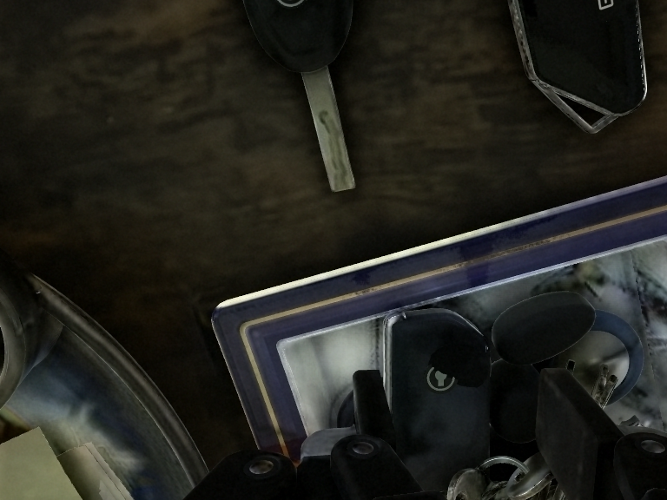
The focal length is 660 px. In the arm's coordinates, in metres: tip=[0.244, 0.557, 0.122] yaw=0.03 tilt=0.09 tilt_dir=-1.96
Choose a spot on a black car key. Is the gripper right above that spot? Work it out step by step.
Black car key: pixel (319, 26)
Spot straight below the gripper: (439, 338)
Error right in the image ≈ -0.038 m
Error up in the image ≈ 0.092 m
Image right, in the arm's axes = (cos(yaw), sin(yaw)) = (cos(0.03), sin(0.03)) = (1.000, 0.030)
Image up, in the arm's axes = (-sin(yaw), cos(yaw)) = (-0.030, 1.000)
Move = error right * image right + error up * image up = -0.038 * (1.000, 0.030) + 0.092 * (-0.030, 1.000) = (-0.041, 0.091) m
New position = tip + move = (0.244, 0.557) + (-0.041, 0.091) = (0.203, 0.648) m
Distance to move = sqrt((-0.041)^2 + 0.091^2) = 0.100 m
Lined up (within 0.02 m)? 0.100 >= 0.02, so no
